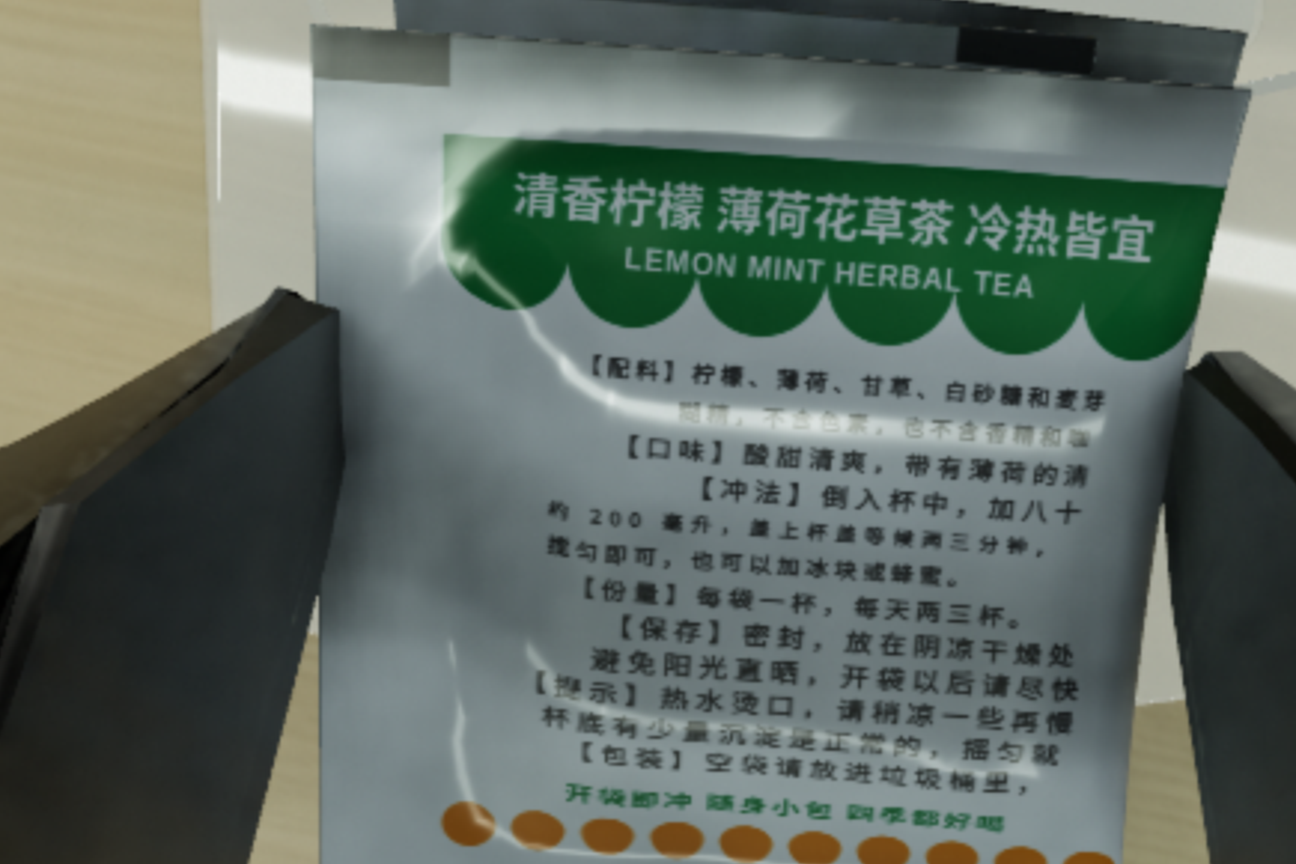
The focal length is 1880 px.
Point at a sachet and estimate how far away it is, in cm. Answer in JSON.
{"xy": [793, 415], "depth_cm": 14.2}
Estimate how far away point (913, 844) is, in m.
0.16
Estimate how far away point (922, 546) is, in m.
0.15
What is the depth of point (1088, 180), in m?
0.14
